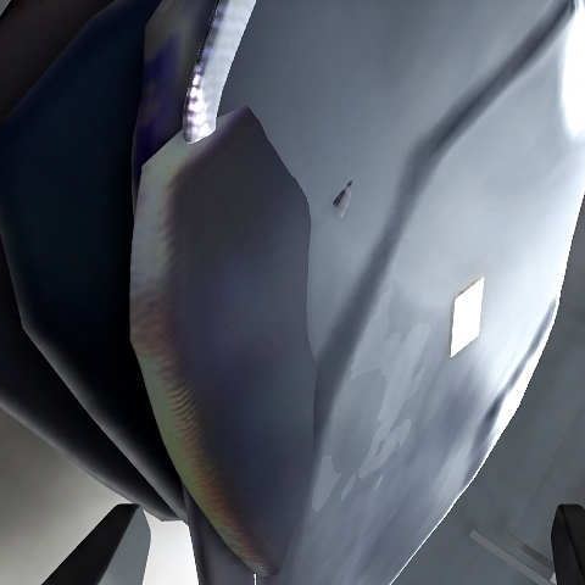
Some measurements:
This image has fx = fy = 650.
[request] How much lateral travel brings the tool tip in line with the dark fabric panel near 228,363, in cm? Leave out the unit. Count right as positive.
[reply] -3.7
[request] How much lateral travel brings the tool tip in line with the surface at 414,369, in cm? Leave out the unit. Positive means right.
[reply] +1.7
[request] How much lateral travel brings the tool tip in line with the surface at 584,77, in cm? Leave out the unit. Use signs: + is right.
[reply] +8.4
